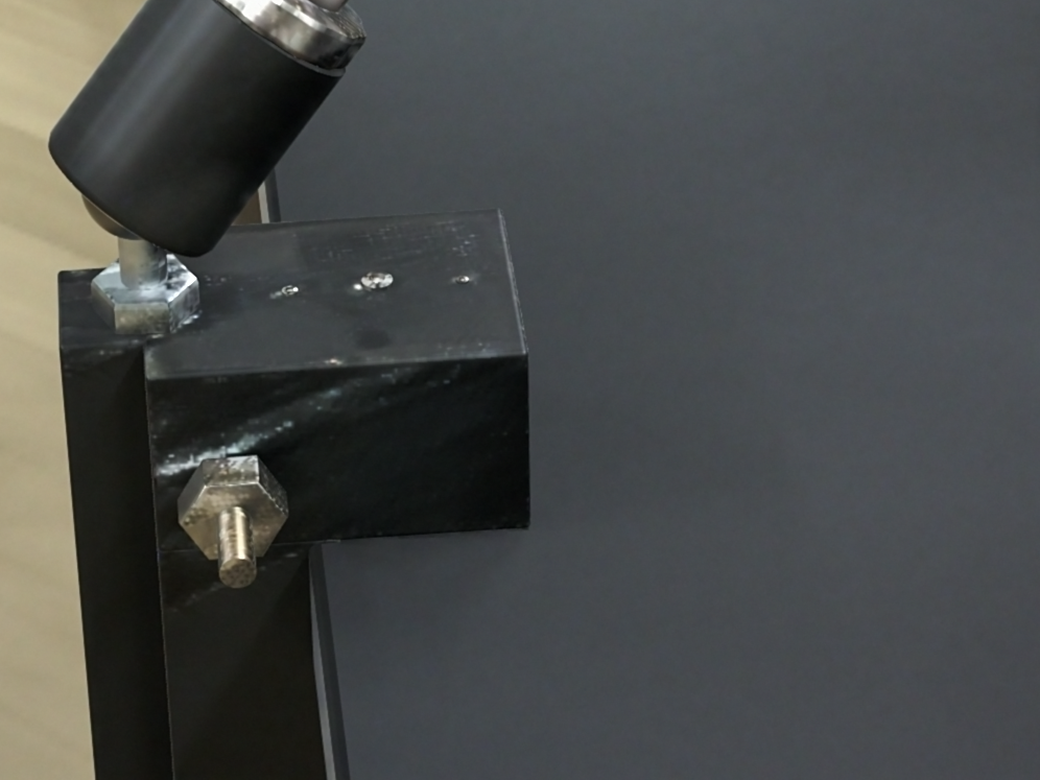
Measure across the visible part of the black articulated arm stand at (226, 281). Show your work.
Physical size ≈ 7.7 cm
Endpoints: (57, 286), (513, 274)
Size in pixels = √((513 − 57)² + (286 − 274)²) = 456 px
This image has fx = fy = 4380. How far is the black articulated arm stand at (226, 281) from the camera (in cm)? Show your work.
Distance = focal length × physical size ÷ size in pixels = 4380 × 7.7 ÷ 456 = 74.0 cm
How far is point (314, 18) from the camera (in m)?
0.70
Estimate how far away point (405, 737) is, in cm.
69.2
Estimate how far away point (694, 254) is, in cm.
80.7
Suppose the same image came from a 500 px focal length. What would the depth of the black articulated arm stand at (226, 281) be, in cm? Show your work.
Distance = focal length × physical size ÷ size in pixels = 500 × 7.7 ÷ 456 = 8.4 cm
